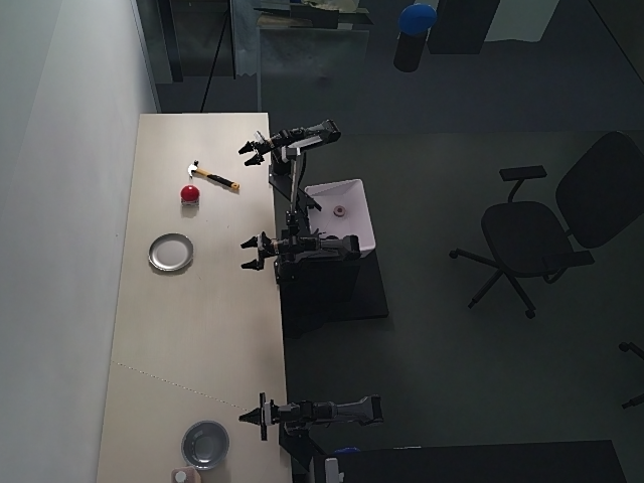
In the real scene, the grey metal bowl at (x=211, y=445) and the silver metal plate at (x=168, y=249) are separated by 0.90 meters, point to point.
A string stretched from the point at (x=70, y=398) to the point at (x=516, y=388) would measure 2.33 meters.
From where the picture was taken, the silver metal plate at (x=168, y=249) is about 2.37 meters away.
The grey metal bowl at (x=211, y=445) appears at a camera distance of 1.92 meters.
Measured in 3D, the distance from the point at (x=103, y=99) to the point at (x=228, y=301) is 0.99 meters.
Between the point at (x=190, y=409) and the point at (x=239, y=163), the distance is 1.27 meters.
Judging by eye, the point at (x=190, y=409) is 1.99 meters from the camera.
